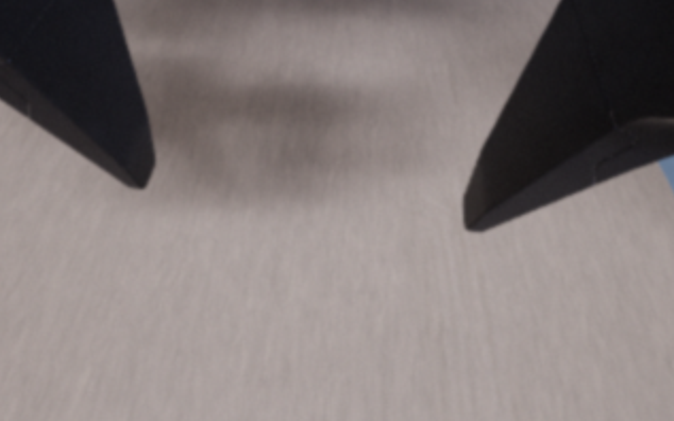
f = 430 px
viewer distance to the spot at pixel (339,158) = 0.262m
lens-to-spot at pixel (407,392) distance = 0.194m
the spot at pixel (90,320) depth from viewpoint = 0.195m
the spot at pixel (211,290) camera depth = 0.209m
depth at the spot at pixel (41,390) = 0.176m
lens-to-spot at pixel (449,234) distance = 0.240m
